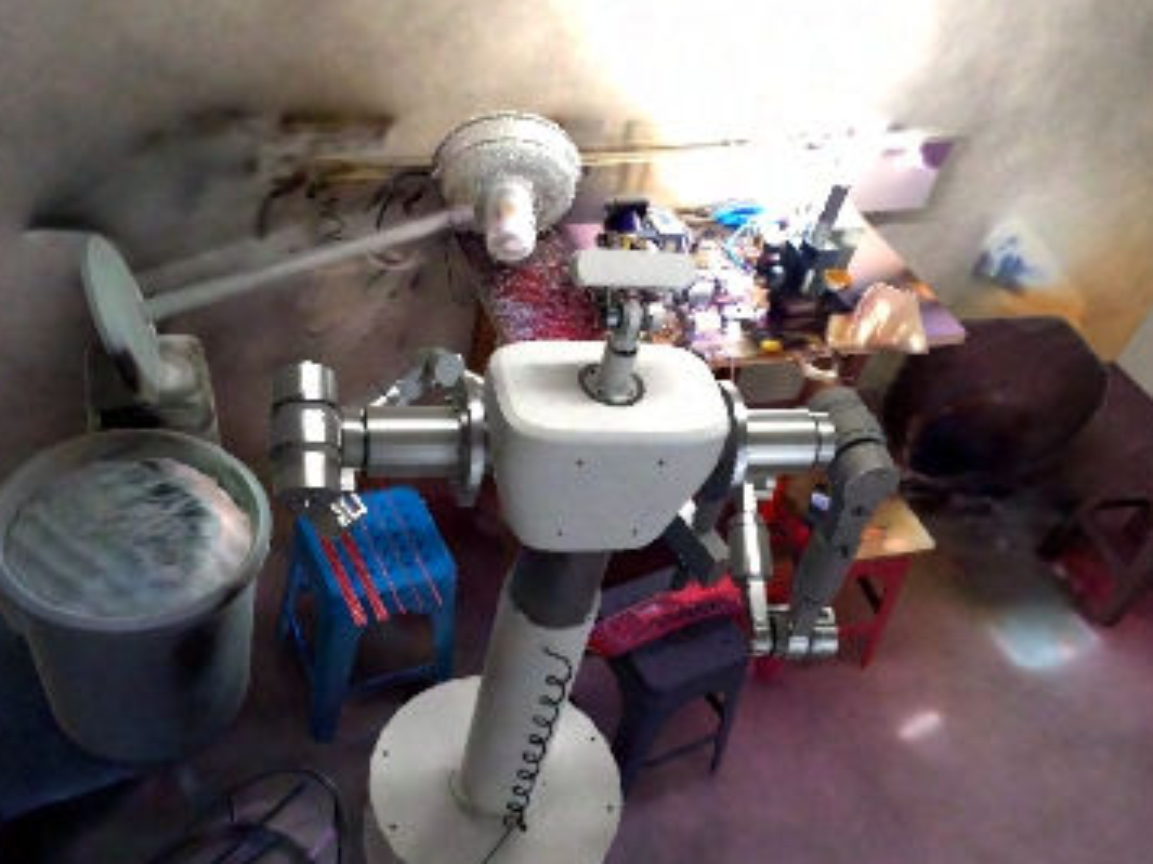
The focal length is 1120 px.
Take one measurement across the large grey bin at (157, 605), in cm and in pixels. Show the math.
Actual span ~ 68.8 cm
Edge pixels: (92, 753), (140, 429)
Span in pixels = sqrt((140 - 92)**2 + (753 - 429)**2) = 328 px
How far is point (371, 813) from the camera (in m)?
2.18
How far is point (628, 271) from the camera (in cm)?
137.9
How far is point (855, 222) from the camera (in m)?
2.52
